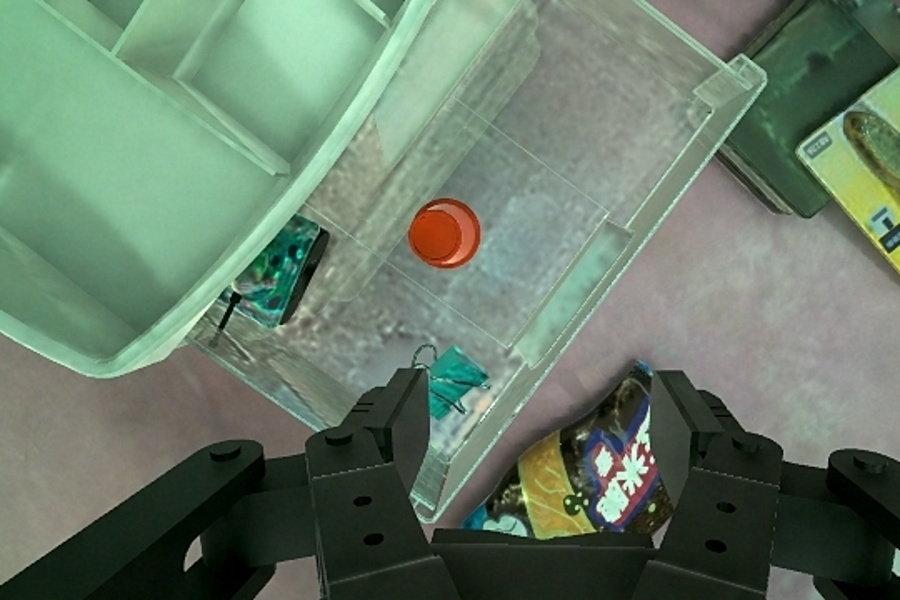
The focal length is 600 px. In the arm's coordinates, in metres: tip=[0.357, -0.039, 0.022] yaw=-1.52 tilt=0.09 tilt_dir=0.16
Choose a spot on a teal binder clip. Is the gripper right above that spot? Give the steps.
Teal binder clip: pixel (452, 370)
Where the gripper would land: (540, 329)
Offset right in the picture ≈ -0.038 m
Offset up in the picture ≈ -0.020 m
Picture right, in the arm's axes = (cos(yaw), sin(yaw)) = (cos(-1.52), sin(-1.52)) = (0.051, -0.999)
Picture up, in the arm's axes = (-sin(yaw), cos(yaw)) = (0.999, 0.051)
Move = offset right × picture right + offset up × picture up = -0.038 × (0.051, -0.999) + (-0.020) × (0.999, 0.051) = (-0.022, 0.037) m
Goal = tip + move = (0.357, -0.039) + (-0.022, 0.037) = (0.335, -0.002) m
Length of the move = √((-0.022)² + 0.037²) = 0.043 m
Lined up (within 0.02 m)? 0.043 ≥ 0.02, so no
